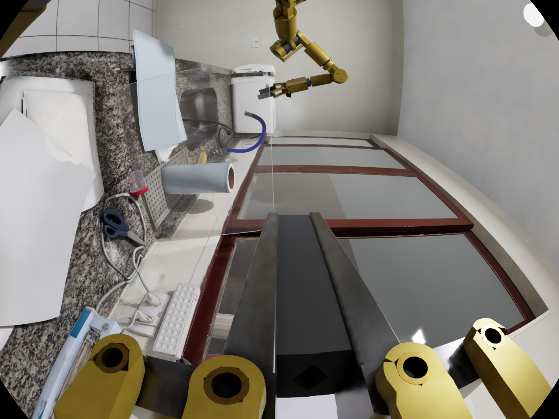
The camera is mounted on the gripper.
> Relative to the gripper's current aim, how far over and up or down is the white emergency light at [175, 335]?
left: 20.8 centimetres, down: 30.6 centimetres
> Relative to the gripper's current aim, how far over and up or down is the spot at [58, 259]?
left: 40.6 centimetres, down: 12.7 centimetres
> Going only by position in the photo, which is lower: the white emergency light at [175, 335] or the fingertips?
the white emergency light at [175, 335]
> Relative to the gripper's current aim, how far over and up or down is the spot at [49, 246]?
left: 40.7 centimetres, down: 9.7 centimetres
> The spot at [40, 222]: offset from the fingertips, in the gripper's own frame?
left: 40.7 centimetres, down: 5.1 centimetres, forward: 11.6 centimetres
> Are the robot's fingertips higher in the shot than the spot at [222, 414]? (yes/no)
yes
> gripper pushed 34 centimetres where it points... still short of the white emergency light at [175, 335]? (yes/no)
no
